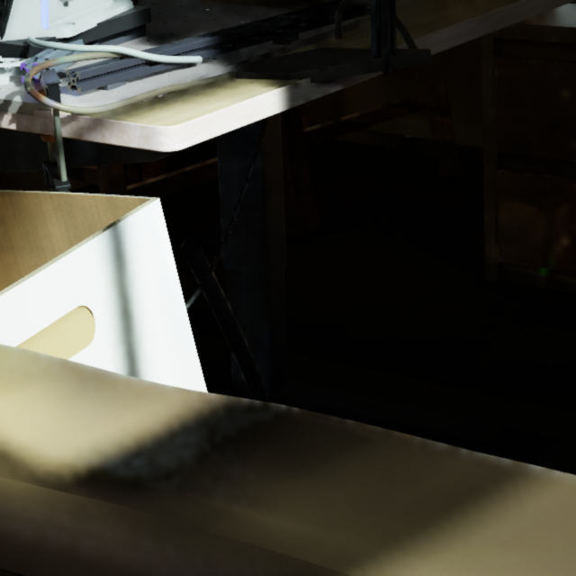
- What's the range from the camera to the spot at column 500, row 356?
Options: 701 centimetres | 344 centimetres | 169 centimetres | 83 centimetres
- 344 centimetres
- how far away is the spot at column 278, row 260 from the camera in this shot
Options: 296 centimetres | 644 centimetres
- 296 centimetres
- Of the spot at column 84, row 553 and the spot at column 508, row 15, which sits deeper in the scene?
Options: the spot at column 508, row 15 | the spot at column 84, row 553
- the spot at column 508, row 15
